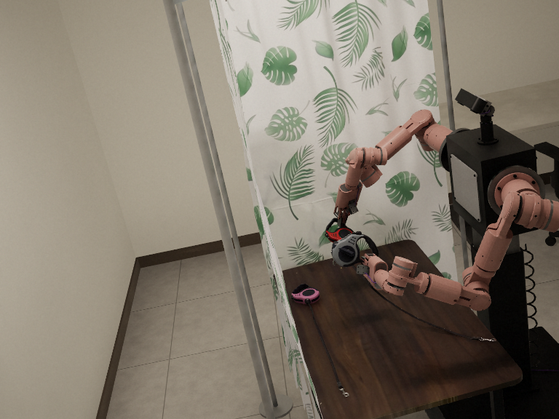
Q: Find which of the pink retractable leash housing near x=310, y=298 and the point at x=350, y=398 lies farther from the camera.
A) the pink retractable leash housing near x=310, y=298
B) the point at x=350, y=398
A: A)
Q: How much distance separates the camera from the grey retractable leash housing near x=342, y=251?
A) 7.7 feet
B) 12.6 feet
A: A)
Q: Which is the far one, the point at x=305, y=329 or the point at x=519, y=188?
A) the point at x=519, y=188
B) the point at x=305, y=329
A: B)
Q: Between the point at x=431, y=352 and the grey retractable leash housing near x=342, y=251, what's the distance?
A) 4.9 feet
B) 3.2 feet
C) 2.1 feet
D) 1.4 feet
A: D)
